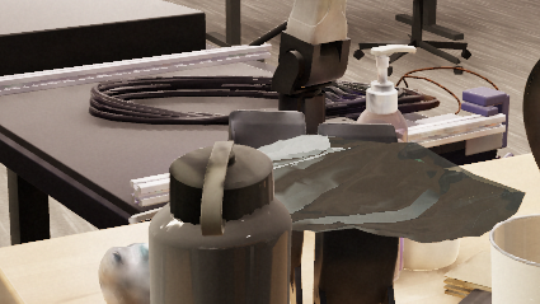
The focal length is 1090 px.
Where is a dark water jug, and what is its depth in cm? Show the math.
Location: (254, 265)
Endpoints: (150, 222), (292, 222)
Apparent size = 292 - 150 = 142 px
True size ~ 8.2 cm
Depth = focal length * true size / apparent size = 1090 * 8.2 / 142 = 62.9 cm
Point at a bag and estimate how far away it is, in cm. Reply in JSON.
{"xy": [411, 172], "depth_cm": 68.4}
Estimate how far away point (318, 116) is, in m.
1.43
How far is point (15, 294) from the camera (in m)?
0.94
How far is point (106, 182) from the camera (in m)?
1.31
